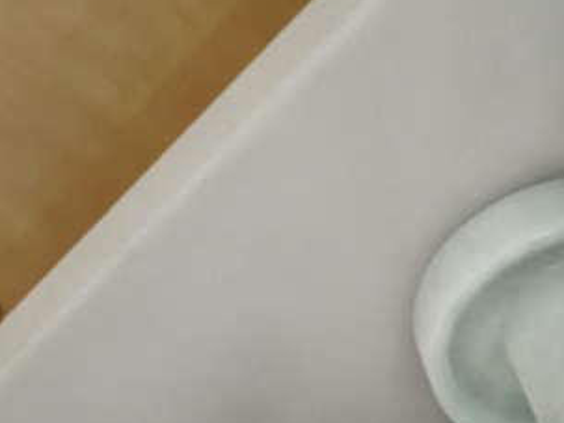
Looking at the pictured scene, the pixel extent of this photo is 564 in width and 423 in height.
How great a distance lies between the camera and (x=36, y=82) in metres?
0.433

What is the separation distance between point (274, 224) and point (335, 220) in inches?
0.74

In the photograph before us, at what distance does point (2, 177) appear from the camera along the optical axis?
1.511 ft

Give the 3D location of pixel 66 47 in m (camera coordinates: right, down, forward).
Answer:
(-0.099, -0.075, 0.424)

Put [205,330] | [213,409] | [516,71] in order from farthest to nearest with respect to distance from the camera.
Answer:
1. [213,409]
2. [205,330]
3. [516,71]

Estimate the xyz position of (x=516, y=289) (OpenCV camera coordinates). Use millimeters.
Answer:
(73, 24, 287)

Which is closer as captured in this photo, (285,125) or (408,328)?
(285,125)

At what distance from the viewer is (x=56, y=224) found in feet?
1.566

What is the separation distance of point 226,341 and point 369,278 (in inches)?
2.09

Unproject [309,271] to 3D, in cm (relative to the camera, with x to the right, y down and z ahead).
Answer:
(0.9, 1.9, 29.4)

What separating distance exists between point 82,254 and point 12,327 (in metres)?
0.043

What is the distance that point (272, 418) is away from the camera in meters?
0.329

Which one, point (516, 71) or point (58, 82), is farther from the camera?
point (58, 82)

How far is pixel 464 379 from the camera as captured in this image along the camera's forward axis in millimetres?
307

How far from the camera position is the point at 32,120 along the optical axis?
443mm

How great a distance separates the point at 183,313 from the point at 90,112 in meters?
0.173

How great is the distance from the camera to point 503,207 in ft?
0.906

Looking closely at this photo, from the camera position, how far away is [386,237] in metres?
0.288

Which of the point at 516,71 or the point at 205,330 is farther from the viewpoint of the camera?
the point at 205,330

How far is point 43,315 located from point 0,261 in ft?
0.632

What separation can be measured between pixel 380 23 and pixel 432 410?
0.149 metres

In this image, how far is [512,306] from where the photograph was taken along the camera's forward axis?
28.9 centimetres

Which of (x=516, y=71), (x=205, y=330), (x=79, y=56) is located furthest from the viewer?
(x=79, y=56)
